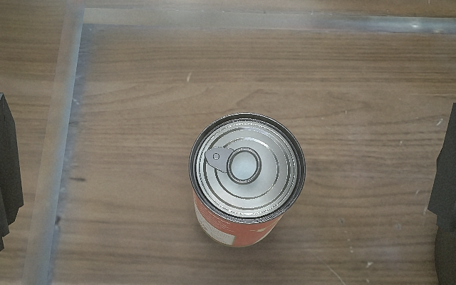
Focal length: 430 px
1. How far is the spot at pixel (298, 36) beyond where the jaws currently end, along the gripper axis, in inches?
about 13.1 inches
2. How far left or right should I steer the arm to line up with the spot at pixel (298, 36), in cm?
7.5 centimetres right
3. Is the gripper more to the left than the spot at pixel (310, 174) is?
yes
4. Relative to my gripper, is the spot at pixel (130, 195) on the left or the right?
left
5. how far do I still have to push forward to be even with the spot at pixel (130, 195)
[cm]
about 22.4 centimetres
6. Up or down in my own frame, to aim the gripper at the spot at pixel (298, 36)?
down
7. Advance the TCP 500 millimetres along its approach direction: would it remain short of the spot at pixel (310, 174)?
no
